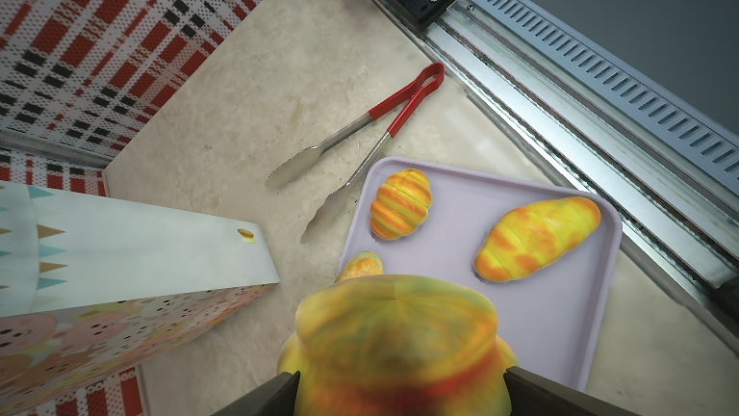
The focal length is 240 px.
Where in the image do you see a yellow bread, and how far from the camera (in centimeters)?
(550, 226), 22.2 centimeters

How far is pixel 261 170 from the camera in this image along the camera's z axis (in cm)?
41.2

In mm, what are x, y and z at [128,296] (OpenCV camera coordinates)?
(-202, 74, 198)

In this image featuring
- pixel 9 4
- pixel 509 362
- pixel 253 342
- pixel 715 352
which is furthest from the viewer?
pixel 9 4

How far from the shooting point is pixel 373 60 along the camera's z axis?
37.0cm

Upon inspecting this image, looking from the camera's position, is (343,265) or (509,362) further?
(343,265)

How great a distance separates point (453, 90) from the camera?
1.043 ft

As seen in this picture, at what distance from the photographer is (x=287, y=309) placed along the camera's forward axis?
0.347m

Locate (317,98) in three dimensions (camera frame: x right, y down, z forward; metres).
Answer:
(-0.088, -0.183, 0.396)

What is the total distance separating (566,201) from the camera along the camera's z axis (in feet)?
0.761

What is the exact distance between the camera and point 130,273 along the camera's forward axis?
0.690 ft

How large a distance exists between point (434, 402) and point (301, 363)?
32 millimetres

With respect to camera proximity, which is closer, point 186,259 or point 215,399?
point 186,259

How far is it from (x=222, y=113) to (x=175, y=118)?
0.146 metres

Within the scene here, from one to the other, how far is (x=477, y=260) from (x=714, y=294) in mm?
193

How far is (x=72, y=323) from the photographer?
0.176 meters

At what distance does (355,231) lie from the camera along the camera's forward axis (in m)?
0.319

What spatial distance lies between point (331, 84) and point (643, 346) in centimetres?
48.6
